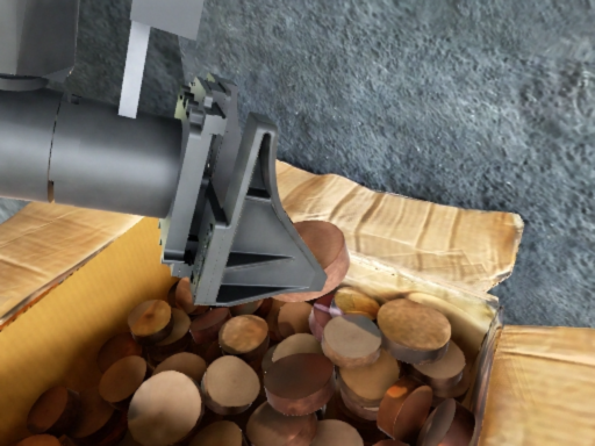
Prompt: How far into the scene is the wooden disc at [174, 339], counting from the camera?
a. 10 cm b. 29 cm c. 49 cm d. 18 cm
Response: c. 49 cm

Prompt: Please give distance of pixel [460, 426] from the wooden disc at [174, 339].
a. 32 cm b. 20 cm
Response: a. 32 cm

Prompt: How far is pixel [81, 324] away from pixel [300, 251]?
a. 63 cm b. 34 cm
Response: b. 34 cm

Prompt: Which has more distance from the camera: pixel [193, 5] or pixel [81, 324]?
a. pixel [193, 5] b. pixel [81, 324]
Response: b. pixel [81, 324]

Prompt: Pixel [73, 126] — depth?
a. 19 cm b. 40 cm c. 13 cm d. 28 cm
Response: a. 19 cm

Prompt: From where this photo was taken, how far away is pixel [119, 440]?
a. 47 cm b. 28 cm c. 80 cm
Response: a. 47 cm

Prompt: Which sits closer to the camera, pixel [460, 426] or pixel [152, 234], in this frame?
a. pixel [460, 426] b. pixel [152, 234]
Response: a. pixel [460, 426]

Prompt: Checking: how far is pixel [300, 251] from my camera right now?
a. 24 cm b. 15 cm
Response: a. 24 cm

